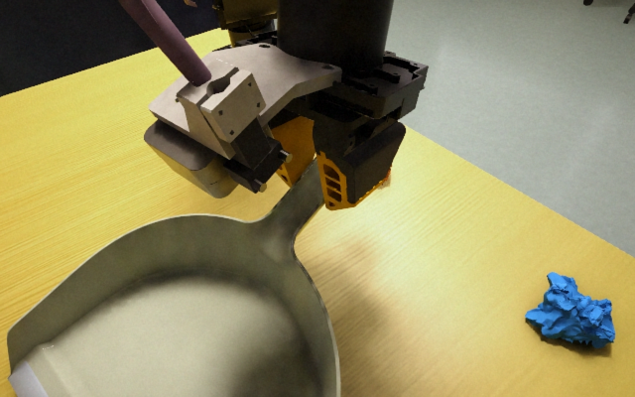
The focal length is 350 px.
Q1. What is the Euclidean distance between the surface at (99, 89) and the blue crumpled paper at (558, 317)? Use a full sentence.
A1. A string stretched from the surface at (99, 89) to the blue crumpled paper at (558, 317) would measure 25.7 in.

Q2. If you measured straight from the surface at (419, 208) to the surface at (93, 203) with a ruler, what would you get? Use a full sentence.
A2. The vector from the surface at (419, 208) to the surface at (93, 203) has a length of 13.3 in.

Q3. quick check: the blue crumpled paper at (558, 317) or the surface at (489, 154) closer to cam? Use a full sentence.
A3. Of the blue crumpled paper at (558, 317) and the surface at (489, 154), the camera is closer to the blue crumpled paper at (558, 317).

Q4. Depth-wise, the surface at (14, 5) or the surface at (55, 100): which comes first? Use a full sentence.
A4. Looking at the surface at (14, 5) and the surface at (55, 100), the camera sits closer to the surface at (55, 100).

